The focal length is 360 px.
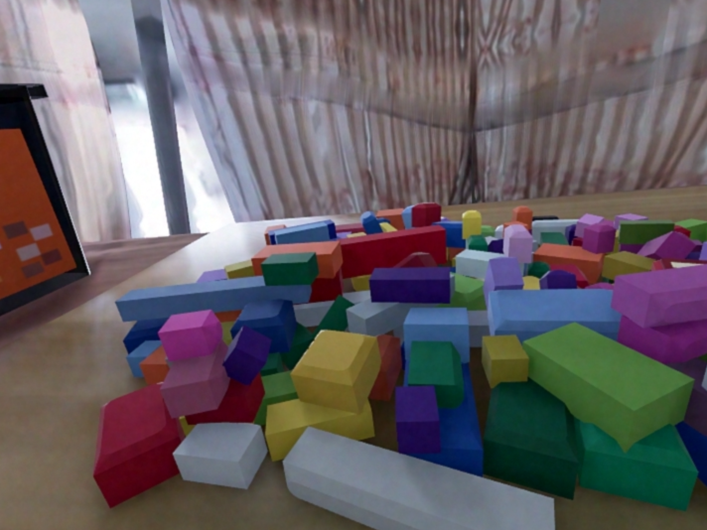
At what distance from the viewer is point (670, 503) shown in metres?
0.061

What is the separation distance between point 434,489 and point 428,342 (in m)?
0.033

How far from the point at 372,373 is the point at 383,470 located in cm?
2.4

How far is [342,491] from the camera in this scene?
0.065 meters

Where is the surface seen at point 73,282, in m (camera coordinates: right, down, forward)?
(-0.197, 0.013, 0.256)

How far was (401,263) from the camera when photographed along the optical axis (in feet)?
0.464

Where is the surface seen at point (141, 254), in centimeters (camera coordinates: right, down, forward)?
(-18.0, -0.9, 30.7)

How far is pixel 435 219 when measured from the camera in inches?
7.05

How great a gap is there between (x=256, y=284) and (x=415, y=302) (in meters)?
0.054

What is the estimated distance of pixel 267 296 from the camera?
4.77 inches

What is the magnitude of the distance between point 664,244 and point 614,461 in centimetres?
9.0

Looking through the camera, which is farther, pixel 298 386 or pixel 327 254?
pixel 327 254

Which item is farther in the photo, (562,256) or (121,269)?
(121,269)

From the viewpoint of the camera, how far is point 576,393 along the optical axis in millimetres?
68

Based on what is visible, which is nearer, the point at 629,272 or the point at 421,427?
the point at 421,427

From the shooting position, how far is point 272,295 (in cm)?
12.1

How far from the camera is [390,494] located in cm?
6.2

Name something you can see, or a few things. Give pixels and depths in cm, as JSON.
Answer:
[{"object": "lime brick", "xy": [615, 392], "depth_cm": 6.2}, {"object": "white brick", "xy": [198, 463], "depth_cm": 7.7}, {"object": "magenta brick", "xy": [677, 301], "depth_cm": 6.9}, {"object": "purple brick", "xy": [246, 363], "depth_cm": 8.2}, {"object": "lilac brick", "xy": [501, 267], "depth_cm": 10.3}, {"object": "green brick", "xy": [433, 364], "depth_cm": 7.9}]
